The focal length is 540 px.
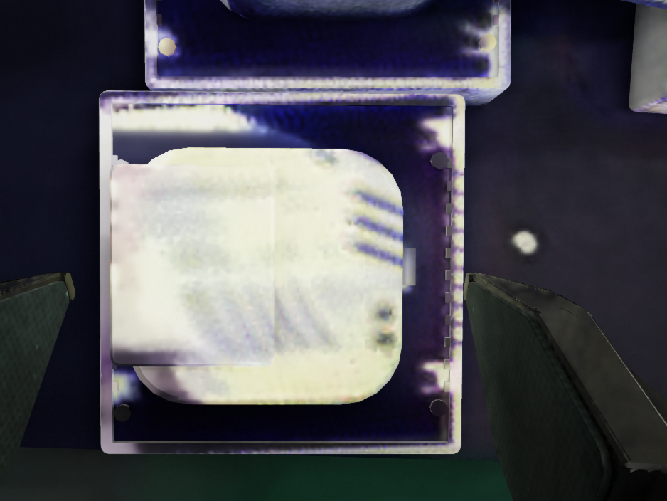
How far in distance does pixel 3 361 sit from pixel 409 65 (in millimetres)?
104

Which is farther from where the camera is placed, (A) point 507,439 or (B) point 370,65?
(B) point 370,65

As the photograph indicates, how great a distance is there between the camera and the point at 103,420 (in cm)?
12.9

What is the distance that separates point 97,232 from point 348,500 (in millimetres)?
114

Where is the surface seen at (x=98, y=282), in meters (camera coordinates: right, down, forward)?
(-0.063, 0.009, 0.144)

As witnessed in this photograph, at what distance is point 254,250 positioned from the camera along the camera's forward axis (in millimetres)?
105

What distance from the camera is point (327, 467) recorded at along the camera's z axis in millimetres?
175

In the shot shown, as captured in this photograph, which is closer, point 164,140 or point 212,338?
point 212,338

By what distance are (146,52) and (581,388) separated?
0.116 m

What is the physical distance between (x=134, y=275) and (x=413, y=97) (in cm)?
7.5

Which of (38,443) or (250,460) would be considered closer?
(38,443)

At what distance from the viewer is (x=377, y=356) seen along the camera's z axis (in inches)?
4.28

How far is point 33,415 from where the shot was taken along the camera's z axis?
14.5 cm

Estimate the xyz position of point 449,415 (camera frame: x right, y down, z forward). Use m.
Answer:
(0.028, 0.040, 0.131)

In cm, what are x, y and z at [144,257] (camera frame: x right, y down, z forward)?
(-3.7, 0.1, 10.5)

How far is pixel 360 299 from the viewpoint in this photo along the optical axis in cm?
10.8

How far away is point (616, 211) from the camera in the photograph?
14.8cm

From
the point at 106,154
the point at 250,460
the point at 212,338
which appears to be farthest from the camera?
the point at 250,460

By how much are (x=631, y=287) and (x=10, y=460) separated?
0.486ft

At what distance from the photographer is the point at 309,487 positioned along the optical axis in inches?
6.90

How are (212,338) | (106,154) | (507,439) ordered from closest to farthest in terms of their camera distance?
(507,439)
(212,338)
(106,154)

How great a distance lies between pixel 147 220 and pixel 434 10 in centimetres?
8.3

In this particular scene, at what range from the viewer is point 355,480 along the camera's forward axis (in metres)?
0.176
